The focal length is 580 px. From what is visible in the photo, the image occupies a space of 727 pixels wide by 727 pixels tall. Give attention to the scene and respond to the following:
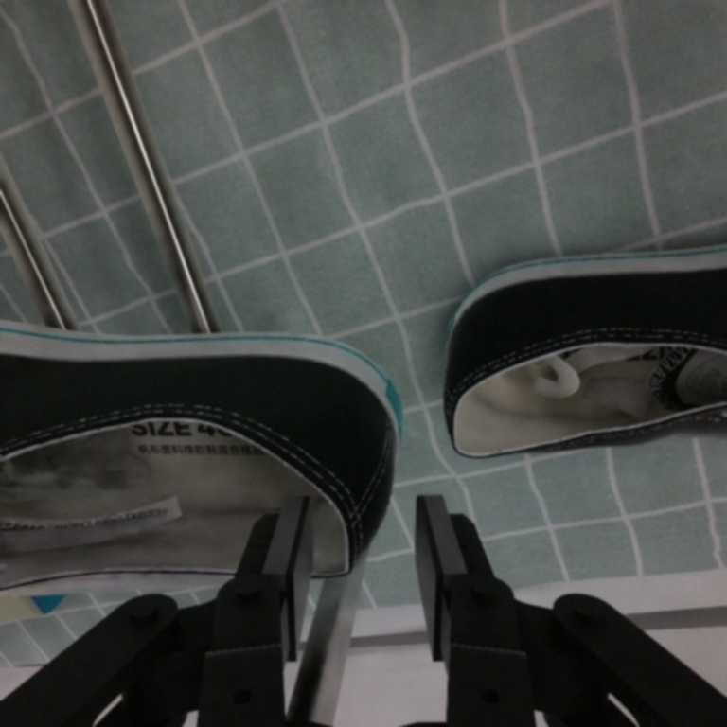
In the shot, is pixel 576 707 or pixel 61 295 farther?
pixel 61 295

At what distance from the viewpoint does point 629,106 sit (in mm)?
228

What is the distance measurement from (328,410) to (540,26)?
0.555 ft

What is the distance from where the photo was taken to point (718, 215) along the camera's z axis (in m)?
0.240

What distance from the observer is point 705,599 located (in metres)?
0.325

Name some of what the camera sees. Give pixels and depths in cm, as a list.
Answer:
- metal shoe rack [166, 224]: 20.4 cm

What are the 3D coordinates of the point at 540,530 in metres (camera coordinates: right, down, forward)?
(0.098, 0.093, 0.323)

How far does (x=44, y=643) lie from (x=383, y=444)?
1.352 ft

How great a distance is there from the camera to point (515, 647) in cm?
9.9

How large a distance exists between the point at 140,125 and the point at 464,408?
0.167 meters

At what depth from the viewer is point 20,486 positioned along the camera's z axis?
21.8cm

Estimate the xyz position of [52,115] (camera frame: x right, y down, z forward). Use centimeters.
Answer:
(-14.3, -11.4, 26.7)

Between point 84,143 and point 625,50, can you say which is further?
point 84,143

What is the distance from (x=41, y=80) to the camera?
26.2cm

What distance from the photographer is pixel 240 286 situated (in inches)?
11.37

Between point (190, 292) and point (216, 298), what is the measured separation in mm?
81

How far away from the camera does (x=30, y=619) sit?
434 mm

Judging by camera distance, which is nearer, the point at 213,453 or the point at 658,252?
the point at 213,453
